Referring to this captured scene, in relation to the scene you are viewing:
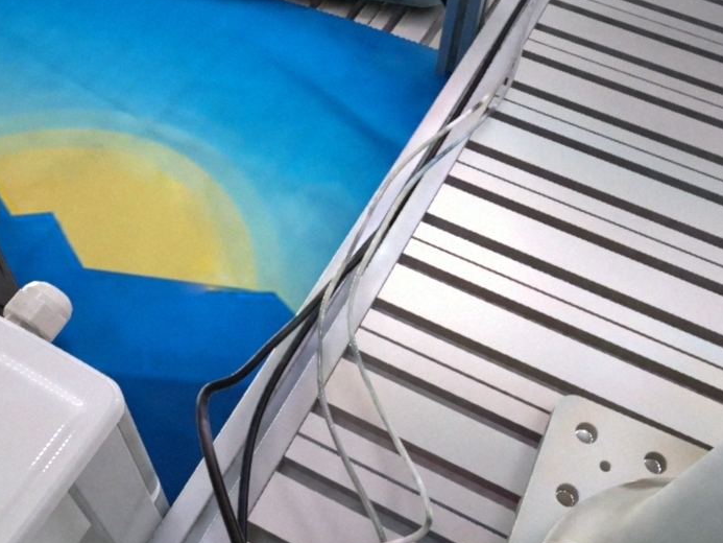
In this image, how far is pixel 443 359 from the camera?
47.3 centimetres

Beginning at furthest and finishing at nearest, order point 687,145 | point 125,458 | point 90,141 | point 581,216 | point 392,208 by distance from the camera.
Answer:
1. point 90,141
2. point 687,145
3. point 581,216
4. point 392,208
5. point 125,458

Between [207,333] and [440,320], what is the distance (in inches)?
6.86

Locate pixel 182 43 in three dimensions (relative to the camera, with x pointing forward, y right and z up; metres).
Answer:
(0.733, -0.169, 0.215)

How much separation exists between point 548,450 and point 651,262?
6.89 inches

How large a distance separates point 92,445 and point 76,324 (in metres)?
0.28

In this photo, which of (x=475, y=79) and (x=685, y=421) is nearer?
(x=685, y=421)

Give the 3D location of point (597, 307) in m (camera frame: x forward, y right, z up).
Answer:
(0.502, 0.152, -0.023)

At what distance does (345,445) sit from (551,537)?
0.12m

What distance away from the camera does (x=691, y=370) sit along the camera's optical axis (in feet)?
1.57

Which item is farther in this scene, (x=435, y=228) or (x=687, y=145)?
(x=687, y=145)

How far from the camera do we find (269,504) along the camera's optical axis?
0.42m

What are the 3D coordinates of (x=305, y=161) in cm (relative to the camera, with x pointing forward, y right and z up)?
(65.6, -4.7, 9.3)

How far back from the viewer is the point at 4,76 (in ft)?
2.27

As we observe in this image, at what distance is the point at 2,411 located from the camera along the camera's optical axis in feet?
0.98

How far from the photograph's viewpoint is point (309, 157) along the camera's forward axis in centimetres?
65.9

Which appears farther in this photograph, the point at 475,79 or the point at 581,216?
the point at 475,79

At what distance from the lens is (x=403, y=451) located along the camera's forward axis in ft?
1.40

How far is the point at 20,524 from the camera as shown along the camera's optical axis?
27.8 cm

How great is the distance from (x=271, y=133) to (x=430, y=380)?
0.994 feet

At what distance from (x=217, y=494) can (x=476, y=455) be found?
0.16m

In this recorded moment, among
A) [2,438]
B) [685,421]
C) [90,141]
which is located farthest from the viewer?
[90,141]

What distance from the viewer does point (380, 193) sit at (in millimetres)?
510
